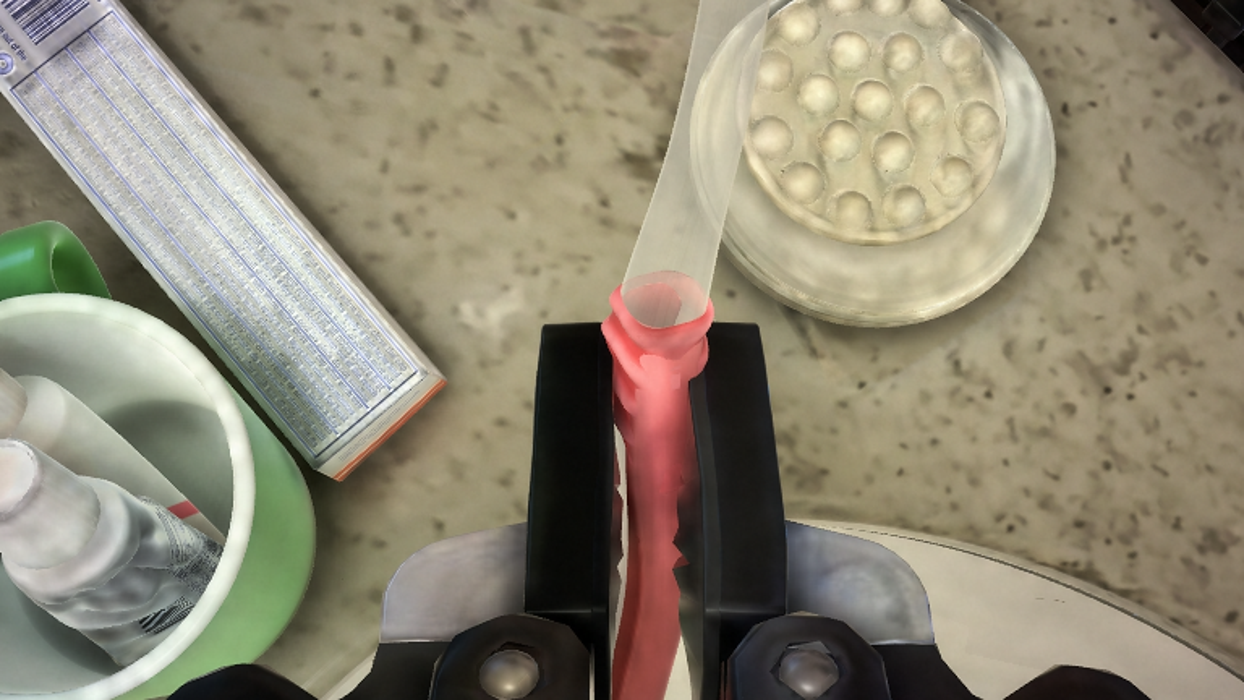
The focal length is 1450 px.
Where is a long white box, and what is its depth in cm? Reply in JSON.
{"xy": [206, 219], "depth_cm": 33.3}
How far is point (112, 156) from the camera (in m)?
0.336
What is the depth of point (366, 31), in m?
0.377
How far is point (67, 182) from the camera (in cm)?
36.6
